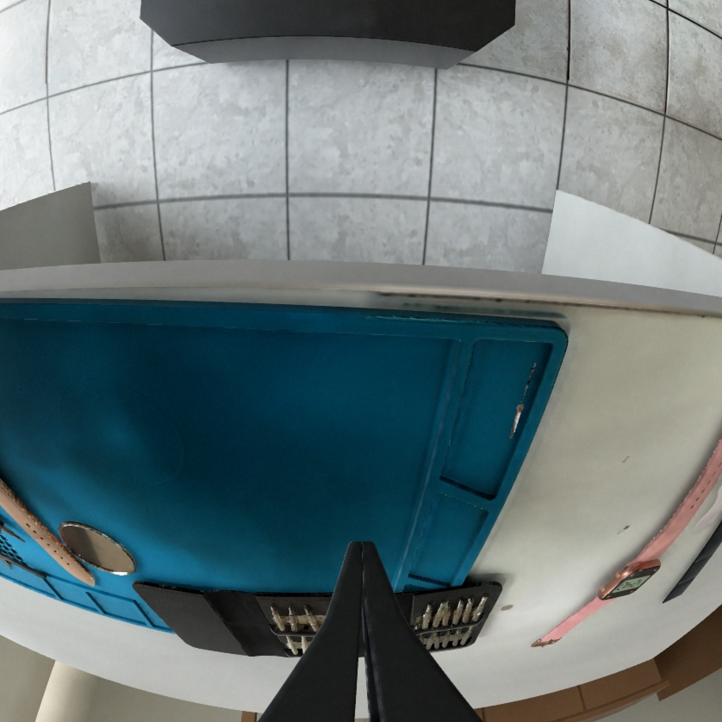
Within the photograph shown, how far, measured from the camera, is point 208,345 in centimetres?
11.1

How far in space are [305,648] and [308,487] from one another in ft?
0.510

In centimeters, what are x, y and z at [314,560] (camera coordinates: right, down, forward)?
(-2.0, 8.9, 16.8)

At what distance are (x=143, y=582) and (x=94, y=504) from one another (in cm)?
6.4

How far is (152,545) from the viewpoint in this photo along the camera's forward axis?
0.166m

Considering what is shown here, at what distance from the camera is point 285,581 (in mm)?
179

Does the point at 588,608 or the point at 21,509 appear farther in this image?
the point at 588,608

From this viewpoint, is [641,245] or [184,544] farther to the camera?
[641,245]

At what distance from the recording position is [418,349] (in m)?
0.113

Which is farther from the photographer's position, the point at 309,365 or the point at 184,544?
the point at 184,544

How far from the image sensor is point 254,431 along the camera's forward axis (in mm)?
127

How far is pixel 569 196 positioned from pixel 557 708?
1691 mm

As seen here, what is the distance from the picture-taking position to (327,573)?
17.4 cm

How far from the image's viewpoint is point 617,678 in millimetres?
1066

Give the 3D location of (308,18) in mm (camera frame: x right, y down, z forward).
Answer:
(-75, -508, 458)

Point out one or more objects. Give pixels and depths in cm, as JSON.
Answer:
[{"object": "pink digital watch", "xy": [635, 572], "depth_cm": 19.0}]

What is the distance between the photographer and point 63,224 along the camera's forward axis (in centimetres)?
70.6

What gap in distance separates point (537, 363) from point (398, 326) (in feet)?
0.150
